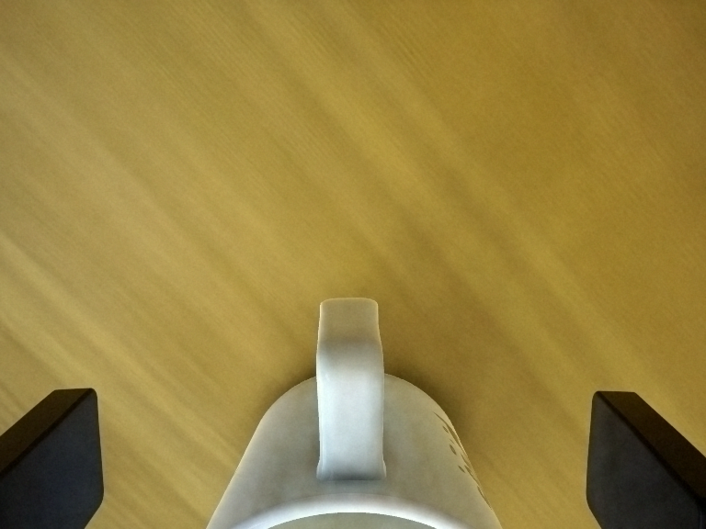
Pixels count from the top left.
| gripper advance to level with point (397, 124) | 3.8 inches |
| gripper approach distance point (262, 462) | 1.9 inches |
| required lateral move for point (301, 433) | Left |
| lateral correction for point (262, 462) | Left |
| point (301, 433) axial distance ahead of gripper | 2.2 inches |
| point (397, 124) alignment move from the gripper axis | Right 0.6 inches; up 2.3 inches |
